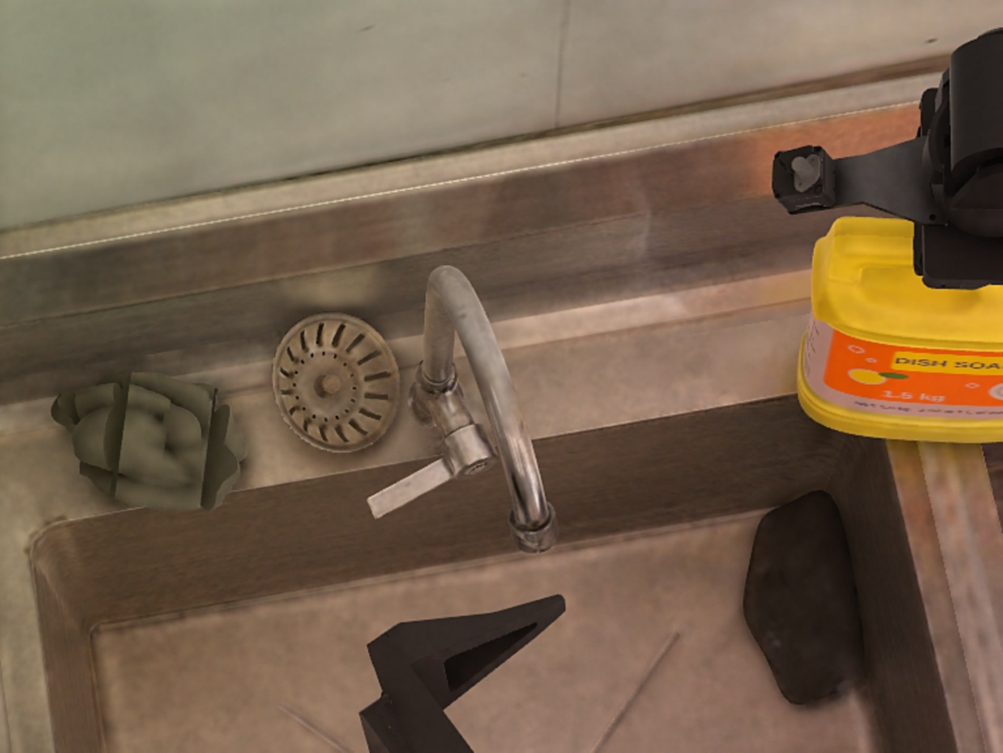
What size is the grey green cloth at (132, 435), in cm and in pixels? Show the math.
Real size: about 11.3 cm
Endpoints: (52, 418), (241, 460)
Size in pixels = sqrt((241 - 52)^2 + (460 - 418)^2) = 194 px
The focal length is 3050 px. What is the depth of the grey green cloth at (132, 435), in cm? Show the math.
Distance from the camera = focal length * real size / size in pixels = 3050 * 11.3 / 194 = 177.7 cm
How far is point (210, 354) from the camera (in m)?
1.777
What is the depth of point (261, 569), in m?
1.912
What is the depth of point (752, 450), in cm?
186.6
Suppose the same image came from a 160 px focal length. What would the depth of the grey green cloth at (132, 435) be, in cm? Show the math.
Distance from the camera = focal length * real size / size in pixels = 160 * 11.3 / 194 = 9.3 cm
